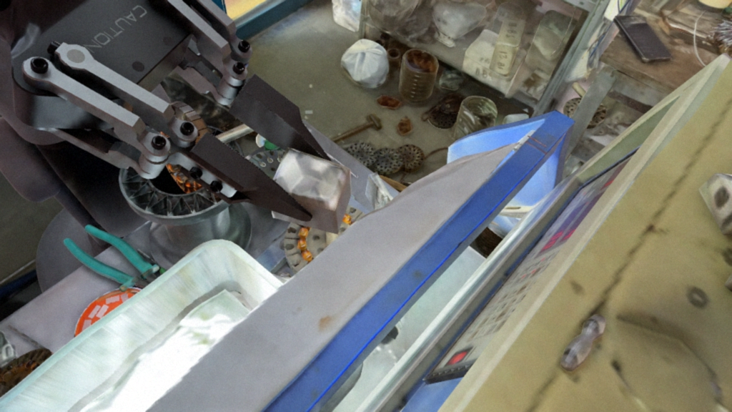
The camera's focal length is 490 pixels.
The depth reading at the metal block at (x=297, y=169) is 9.0 in.
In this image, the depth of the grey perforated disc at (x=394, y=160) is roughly 71.2 in.
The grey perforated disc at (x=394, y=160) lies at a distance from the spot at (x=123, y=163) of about 64.0 in.
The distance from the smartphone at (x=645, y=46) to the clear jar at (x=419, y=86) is 38.1 in.
